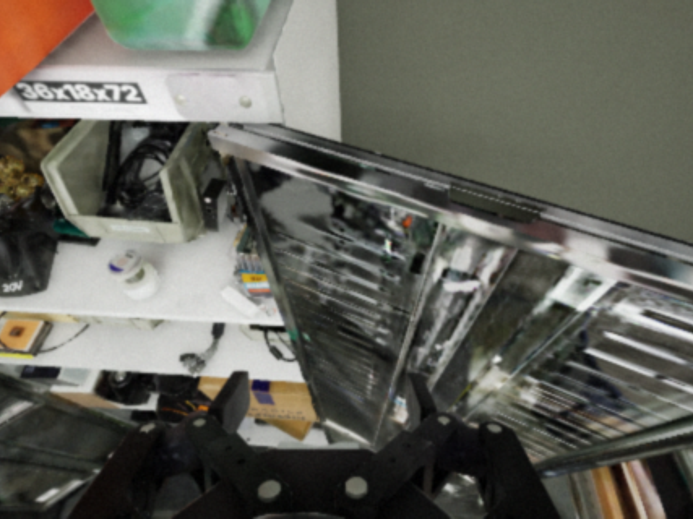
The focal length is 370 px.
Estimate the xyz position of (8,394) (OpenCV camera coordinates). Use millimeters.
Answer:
(-894, 358, 963)

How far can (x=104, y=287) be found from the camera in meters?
0.640

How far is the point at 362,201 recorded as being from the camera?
0.251 meters

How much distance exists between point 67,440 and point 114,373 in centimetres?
39.6

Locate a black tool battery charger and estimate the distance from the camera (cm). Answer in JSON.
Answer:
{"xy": [17, 270], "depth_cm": 62.8}

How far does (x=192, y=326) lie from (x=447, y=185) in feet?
2.907

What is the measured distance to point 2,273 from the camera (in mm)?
622

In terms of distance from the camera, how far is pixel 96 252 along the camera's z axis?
2.251 feet

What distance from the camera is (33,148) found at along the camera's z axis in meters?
0.654

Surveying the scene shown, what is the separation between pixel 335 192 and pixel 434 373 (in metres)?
0.251

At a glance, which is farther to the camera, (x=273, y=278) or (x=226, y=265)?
(x=226, y=265)

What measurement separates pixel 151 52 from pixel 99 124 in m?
0.522

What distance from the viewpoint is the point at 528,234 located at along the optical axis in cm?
19.3

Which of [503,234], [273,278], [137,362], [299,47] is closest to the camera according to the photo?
[503,234]

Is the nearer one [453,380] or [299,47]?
[299,47]

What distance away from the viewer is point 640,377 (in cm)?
26.3

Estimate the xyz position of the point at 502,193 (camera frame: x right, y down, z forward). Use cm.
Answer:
(8.9, -3.8, 21.1)

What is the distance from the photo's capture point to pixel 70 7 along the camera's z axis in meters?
0.244

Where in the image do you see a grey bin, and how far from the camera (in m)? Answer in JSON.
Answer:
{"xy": [77, 158], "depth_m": 0.608}
